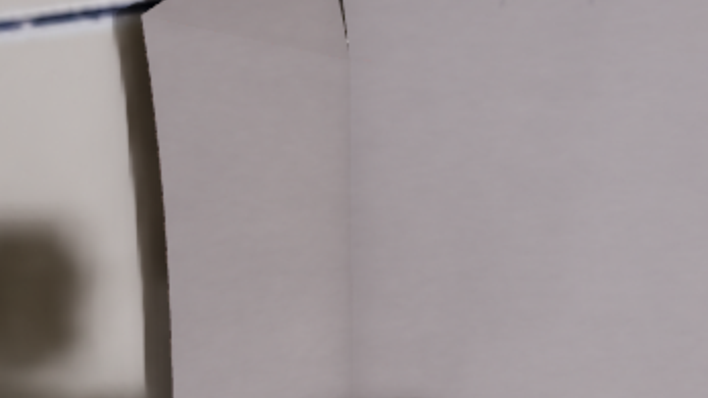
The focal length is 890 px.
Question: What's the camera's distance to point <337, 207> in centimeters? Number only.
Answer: 19.6

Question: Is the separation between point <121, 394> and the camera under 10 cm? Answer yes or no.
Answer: No.

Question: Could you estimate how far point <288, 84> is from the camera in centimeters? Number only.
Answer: 18.4

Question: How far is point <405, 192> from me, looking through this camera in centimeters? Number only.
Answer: 19.9

